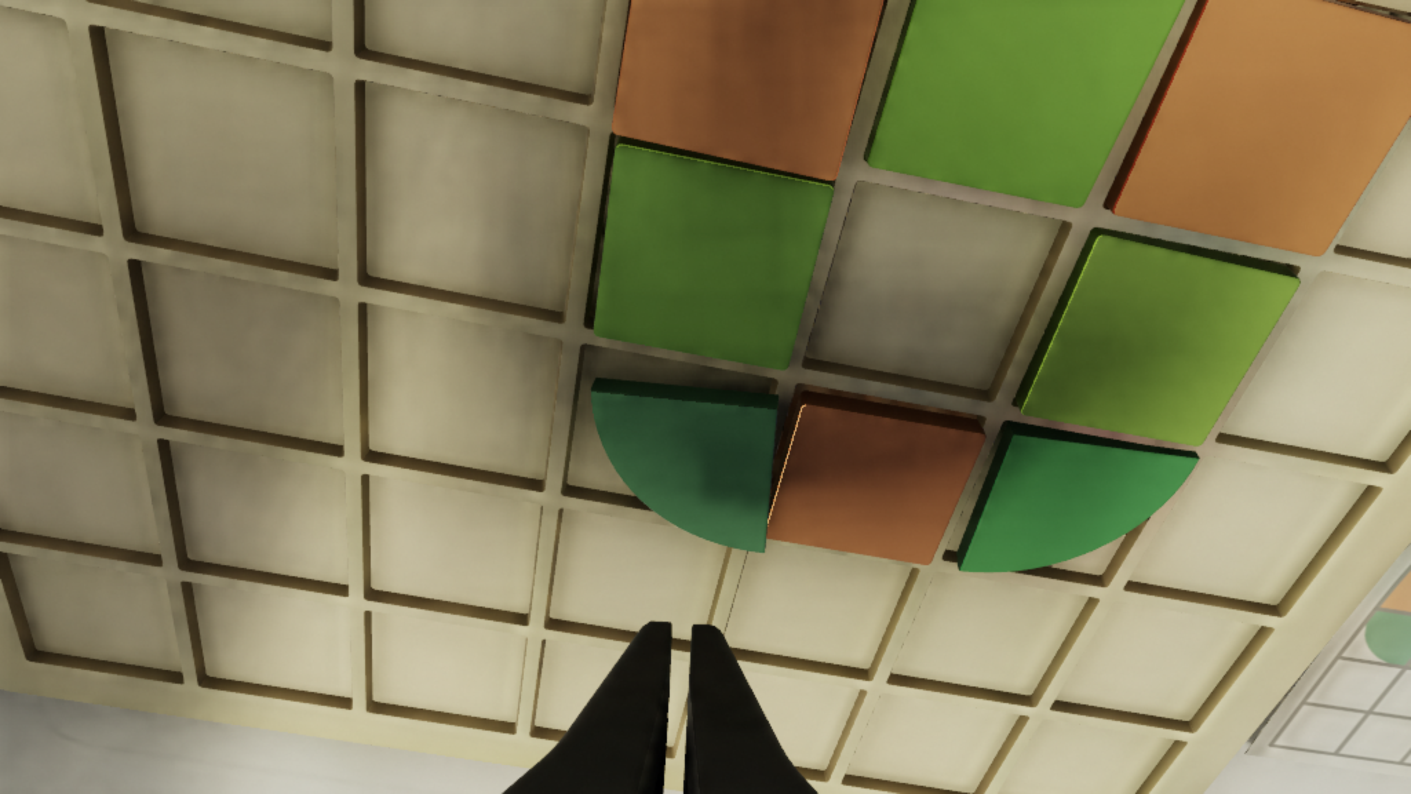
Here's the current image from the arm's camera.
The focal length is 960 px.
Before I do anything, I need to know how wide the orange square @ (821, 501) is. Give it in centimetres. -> Around 3 cm.
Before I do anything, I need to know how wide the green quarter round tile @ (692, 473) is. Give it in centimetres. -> Around 2 cm.
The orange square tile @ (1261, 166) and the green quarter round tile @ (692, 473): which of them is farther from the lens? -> The green quarter round tile.
